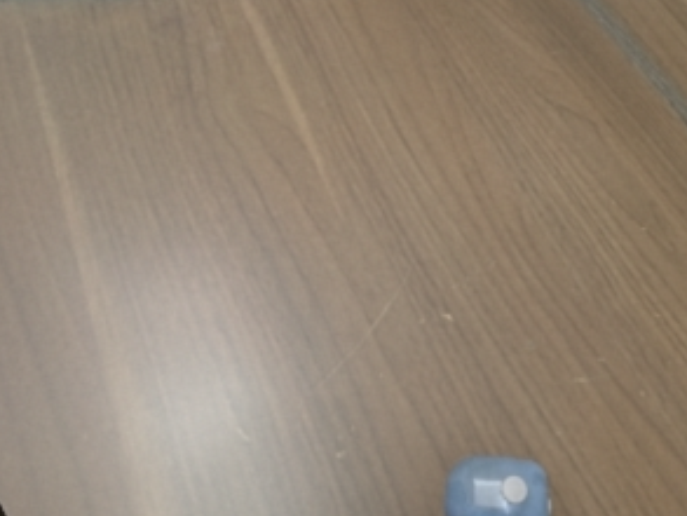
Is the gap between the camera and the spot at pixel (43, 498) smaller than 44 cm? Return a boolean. true
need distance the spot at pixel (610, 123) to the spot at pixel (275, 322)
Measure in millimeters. The distance is about 237 mm.
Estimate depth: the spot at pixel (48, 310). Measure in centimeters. It's about 21.2 cm away.
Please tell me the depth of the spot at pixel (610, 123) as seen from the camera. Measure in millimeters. The depth is 281 mm.
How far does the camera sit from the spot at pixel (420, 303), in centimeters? About 21.4 cm from the camera.
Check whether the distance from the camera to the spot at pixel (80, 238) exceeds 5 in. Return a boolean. true
